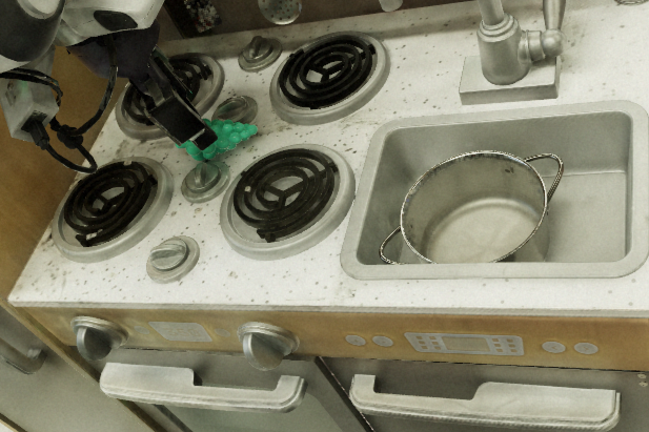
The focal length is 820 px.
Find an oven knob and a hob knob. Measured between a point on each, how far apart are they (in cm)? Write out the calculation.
Oven knob: pixel (92, 346), depth: about 80.8 cm
Hob knob: pixel (170, 248), depth: about 76.0 cm
Difference in the image plane: about 13.3 cm
Depth difference = 80.8 - 76.0 = 4.8 cm
Straight-line distance = sqrt(difference in the image plane^2 + depth difference^2) = sqrt(13.3^2 + 4.8^2) = 14.1 cm
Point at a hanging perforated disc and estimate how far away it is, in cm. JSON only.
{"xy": [268, 15], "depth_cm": 87.3}
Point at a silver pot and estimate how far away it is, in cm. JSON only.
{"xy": [504, 217], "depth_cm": 76.8}
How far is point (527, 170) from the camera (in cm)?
72.3
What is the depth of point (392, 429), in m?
0.883
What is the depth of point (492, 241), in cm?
75.4
